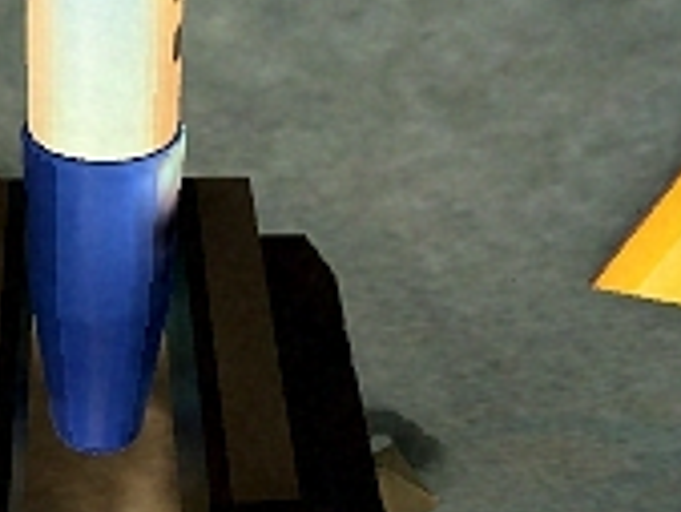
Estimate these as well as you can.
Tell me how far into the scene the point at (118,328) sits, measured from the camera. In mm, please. 132 mm.
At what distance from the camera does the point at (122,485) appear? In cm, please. 48 cm.
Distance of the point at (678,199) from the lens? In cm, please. 40 cm.
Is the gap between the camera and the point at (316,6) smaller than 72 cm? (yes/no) Yes.
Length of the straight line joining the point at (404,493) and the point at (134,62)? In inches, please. 17 in.
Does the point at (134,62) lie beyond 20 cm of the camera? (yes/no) No.
